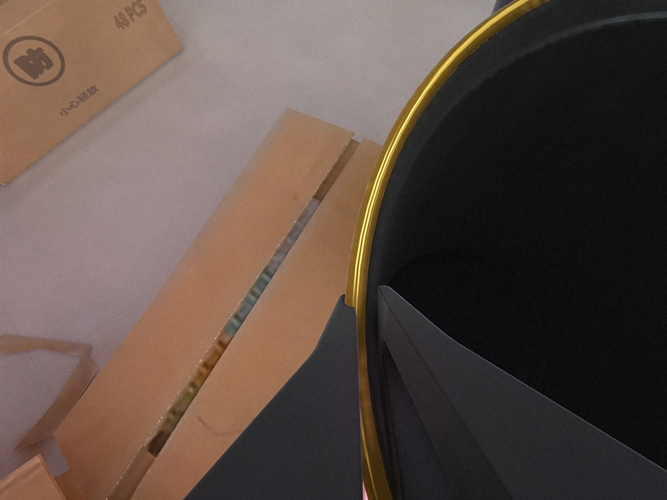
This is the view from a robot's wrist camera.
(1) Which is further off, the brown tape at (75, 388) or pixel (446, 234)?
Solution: The brown tape at (75, 388)
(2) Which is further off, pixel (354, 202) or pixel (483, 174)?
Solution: Pixel (354, 202)
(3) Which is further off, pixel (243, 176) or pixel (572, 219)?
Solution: Pixel (243, 176)
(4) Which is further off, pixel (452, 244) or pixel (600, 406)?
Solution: Pixel (452, 244)
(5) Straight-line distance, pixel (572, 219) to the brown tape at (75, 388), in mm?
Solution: 991 mm
